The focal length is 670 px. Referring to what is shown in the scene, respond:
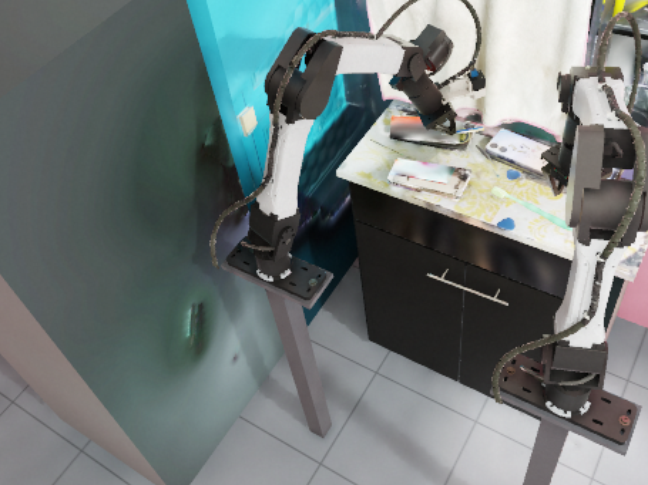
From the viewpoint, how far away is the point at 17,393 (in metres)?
2.030

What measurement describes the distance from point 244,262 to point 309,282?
0.146 m

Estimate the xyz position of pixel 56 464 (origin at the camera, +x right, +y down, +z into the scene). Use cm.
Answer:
(-74.3, 61.5, 187.0)

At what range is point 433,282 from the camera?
1.565 m

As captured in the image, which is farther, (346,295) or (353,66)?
(346,295)

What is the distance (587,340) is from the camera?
0.938 metres

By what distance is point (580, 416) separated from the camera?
3.394ft

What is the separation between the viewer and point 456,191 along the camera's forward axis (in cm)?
135.0

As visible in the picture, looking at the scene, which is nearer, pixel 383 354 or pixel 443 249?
pixel 443 249

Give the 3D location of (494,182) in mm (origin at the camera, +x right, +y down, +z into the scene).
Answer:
(352, -124, 1374)

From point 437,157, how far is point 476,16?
12.58 inches

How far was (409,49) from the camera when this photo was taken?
46.01 inches

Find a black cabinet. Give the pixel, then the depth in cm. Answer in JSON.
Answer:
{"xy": [533, 262], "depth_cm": 132.3}

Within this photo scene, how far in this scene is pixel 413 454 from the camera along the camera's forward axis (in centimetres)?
177.3

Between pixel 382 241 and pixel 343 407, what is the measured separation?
56.8cm

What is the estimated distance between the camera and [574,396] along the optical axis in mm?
994

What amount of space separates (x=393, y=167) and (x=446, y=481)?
32.99 inches

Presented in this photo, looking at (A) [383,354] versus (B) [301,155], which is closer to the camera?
(B) [301,155]

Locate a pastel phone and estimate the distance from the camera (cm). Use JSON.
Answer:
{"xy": [502, 138], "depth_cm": 143.5}
